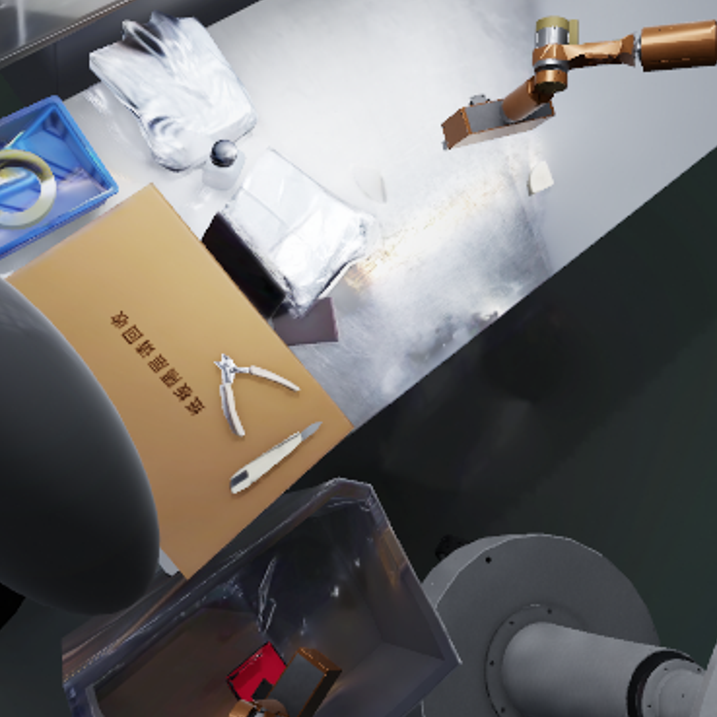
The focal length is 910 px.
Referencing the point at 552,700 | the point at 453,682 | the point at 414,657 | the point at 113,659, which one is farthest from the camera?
the point at 453,682

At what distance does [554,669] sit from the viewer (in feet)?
5.394

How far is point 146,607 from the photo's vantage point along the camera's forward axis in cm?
145.0

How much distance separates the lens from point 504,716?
1.797m

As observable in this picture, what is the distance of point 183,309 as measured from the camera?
1371 mm

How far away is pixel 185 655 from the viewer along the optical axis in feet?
5.233

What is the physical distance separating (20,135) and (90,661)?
30.74 inches

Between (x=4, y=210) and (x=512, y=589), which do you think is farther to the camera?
(x=512, y=589)

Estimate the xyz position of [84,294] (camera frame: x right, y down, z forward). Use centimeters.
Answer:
(-39.8, -9.4, 133.2)

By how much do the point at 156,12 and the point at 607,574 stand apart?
4.603 feet

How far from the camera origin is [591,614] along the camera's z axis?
190.3cm

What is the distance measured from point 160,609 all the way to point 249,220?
60.0cm

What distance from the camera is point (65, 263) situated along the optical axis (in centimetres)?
133.1

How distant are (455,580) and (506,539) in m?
0.140

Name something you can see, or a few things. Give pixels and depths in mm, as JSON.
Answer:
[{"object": "dark brown rectangular plate", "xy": [323, 327], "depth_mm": 1482}, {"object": "blue plastic crate", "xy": [30, 129], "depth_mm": 1382}]

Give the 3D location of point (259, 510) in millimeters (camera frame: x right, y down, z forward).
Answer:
(-144, 219, 1345)

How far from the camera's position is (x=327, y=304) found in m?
1.492

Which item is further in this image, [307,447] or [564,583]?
[564,583]
